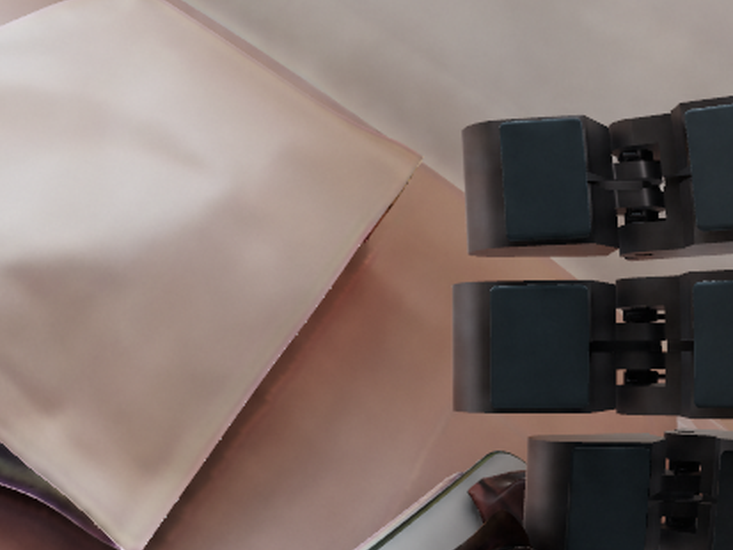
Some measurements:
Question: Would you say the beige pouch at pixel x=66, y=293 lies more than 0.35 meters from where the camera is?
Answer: no

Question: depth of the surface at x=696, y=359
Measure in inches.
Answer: About 4.3 inches from the camera.

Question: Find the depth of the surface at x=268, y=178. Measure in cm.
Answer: 25.6 centimeters or so.

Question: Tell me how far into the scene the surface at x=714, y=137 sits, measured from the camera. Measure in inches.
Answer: Maybe 4.3 inches.

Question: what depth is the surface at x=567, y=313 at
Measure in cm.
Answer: That's 11.8 centimeters.

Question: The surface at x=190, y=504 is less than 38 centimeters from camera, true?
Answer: yes

